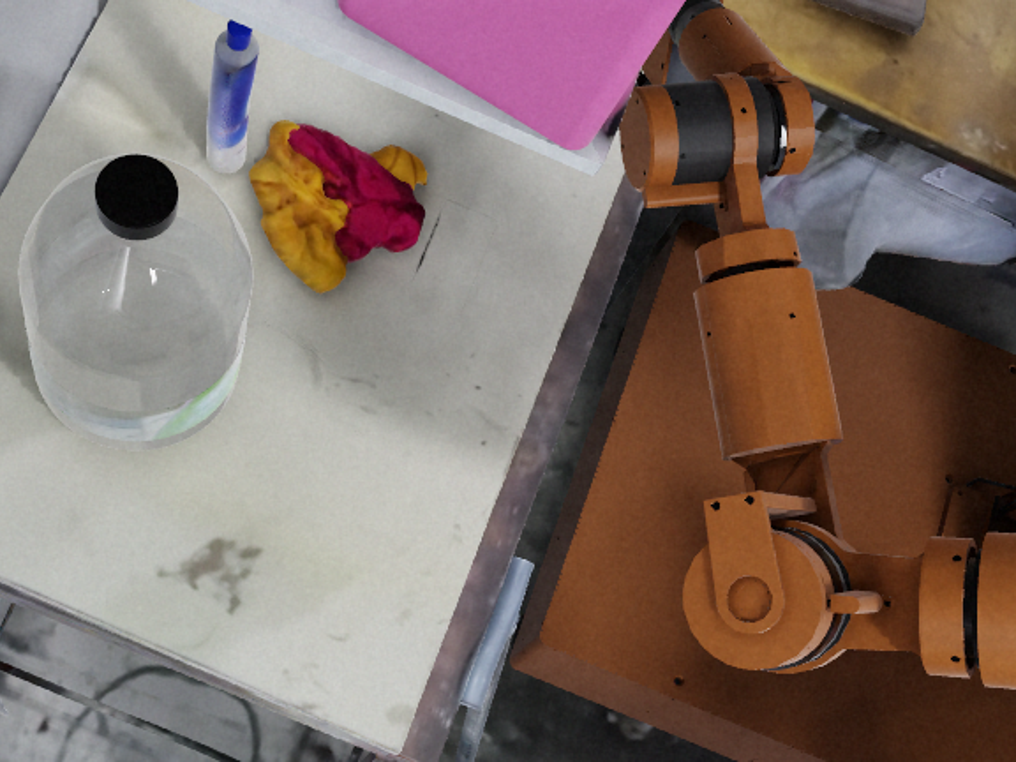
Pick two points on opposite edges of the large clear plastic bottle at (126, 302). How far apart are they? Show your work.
Real size: about 14.9 cm
Opposite edges: (21, 302), (250, 302)
Size in pixels = 250 - 21 = 229 px
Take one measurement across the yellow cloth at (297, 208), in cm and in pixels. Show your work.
Real size: about 5.8 cm
Opposite edges: (262, 230), (324, 193)
Size in pixels = sqrt((324 - 262)^2 + (230 - 193)^2) = 72 px
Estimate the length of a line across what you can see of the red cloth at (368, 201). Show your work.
Real size: about 10.9 cm
Opposite edges: (337, 135), (392, 251)
Size in pixels = sqrt((392 - 337)^2 + (251 - 135)^2) = 128 px
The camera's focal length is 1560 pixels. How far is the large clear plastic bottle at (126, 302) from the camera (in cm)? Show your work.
Distance = focal length * real size / size in pixels = 1560 * 14.9 / 229 = 101.5 cm
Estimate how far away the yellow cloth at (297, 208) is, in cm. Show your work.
Distance = focal length * real size / size in pixels = 1560 * 5.8 / 72 = 125.7 cm
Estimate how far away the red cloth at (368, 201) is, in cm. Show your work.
Distance = focal length * real size / size in pixels = 1560 * 10.9 / 128 = 132.8 cm
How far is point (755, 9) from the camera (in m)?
1.388
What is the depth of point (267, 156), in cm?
127.7
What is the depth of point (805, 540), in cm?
83.6
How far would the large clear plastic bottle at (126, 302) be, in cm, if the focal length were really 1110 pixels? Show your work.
Distance = focal length * real size / size in pixels = 1110 * 14.9 / 229 = 72.2 cm
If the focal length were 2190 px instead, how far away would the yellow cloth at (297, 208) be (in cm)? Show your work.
Distance = focal length * real size / size in pixels = 2190 * 5.8 / 72 = 176.4 cm
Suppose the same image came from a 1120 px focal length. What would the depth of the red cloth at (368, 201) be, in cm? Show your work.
Distance = focal length * real size / size in pixels = 1120 * 10.9 / 128 = 95.4 cm
